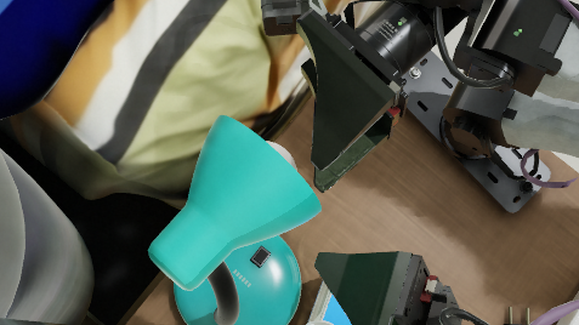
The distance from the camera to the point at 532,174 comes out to 95.6 centimeters.
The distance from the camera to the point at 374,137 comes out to 78.4 centimeters.
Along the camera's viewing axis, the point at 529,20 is 73.1 centimeters out.
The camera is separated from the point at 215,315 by 88.6 centimeters.
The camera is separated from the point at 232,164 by 68.2 centimeters.
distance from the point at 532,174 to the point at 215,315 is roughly 36.6 centimeters
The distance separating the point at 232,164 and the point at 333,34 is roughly 13.0 centimeters.
